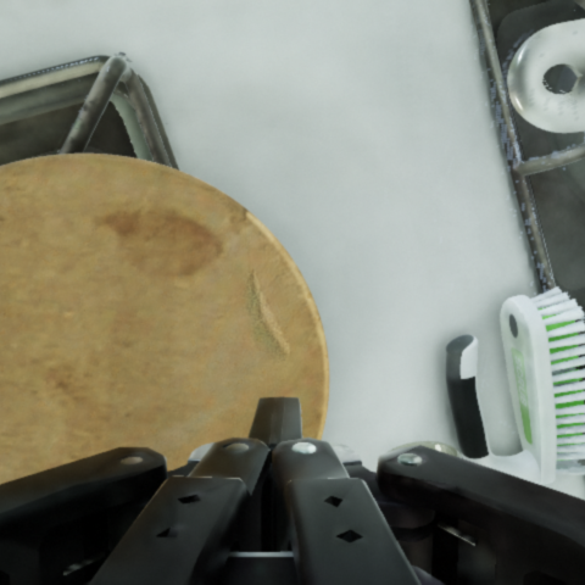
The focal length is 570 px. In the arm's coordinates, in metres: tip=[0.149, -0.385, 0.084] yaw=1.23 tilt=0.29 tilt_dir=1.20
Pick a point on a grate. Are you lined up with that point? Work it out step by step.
Grate: pixel (497, 92)
Going straight down, the gripper lands at: (228, 370)
Offset right in the image ~ 0.149 m
Offset up in the image ~ 0.127 m
Image right, in the arm's axes = (cos(yaw), sin(yaw)) = (cos(1.23), sin(1.23)) = (0.334, 0.942)
Image up, in the arm's axes = (-sin(yaw), cos(yaw)) = (-0.942, 0.334)
Move = offset right * image right + offset up * image up = 0.149 * (0.334, 0.942) + 0.127 * (-0.942, 0.334) = (-0.070, 0.183) m
New position = tip + move = (0.149, -0.385) + (-0.070, 0.183) = (0.079, -0.202) m
Length of the move = sqrt((-0.070)**2 + 0.183**2) = 0.196 m
Lined up (within 0.02 m)? 0.196 >= 0.02, so no
